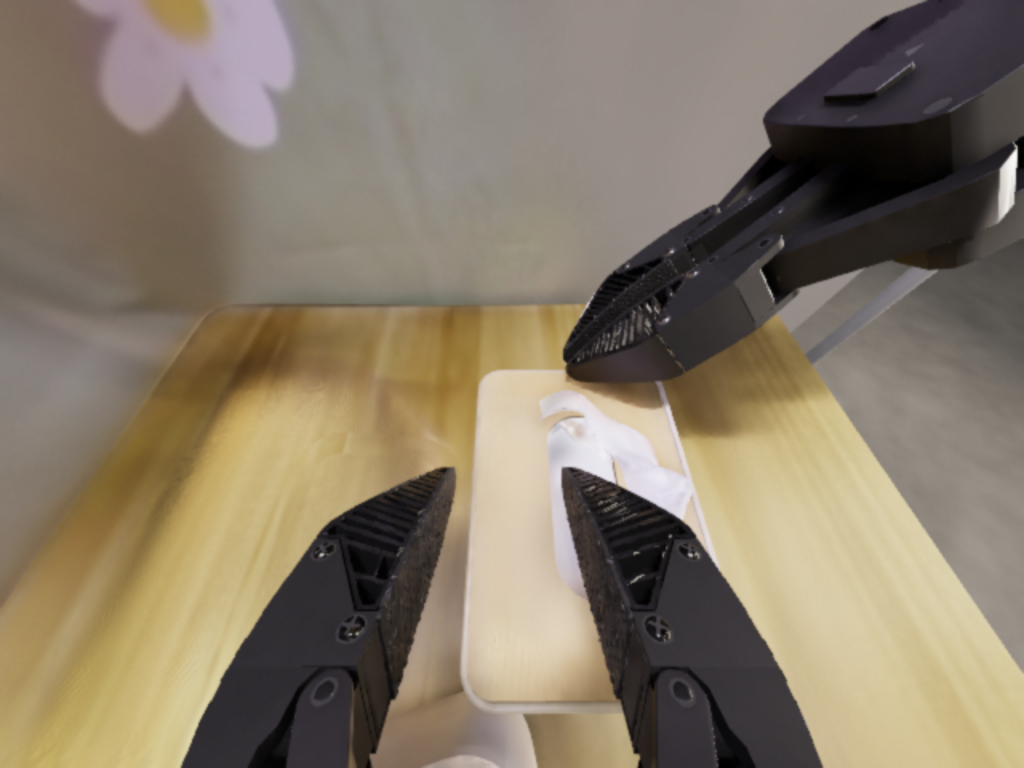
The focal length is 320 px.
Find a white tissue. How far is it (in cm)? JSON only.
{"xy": [642, 471], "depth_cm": 14.1}
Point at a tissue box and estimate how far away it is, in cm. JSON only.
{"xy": [485, 704], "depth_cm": 10.6}
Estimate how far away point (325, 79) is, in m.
0.22
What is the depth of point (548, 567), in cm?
12.9
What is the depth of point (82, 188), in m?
0.21
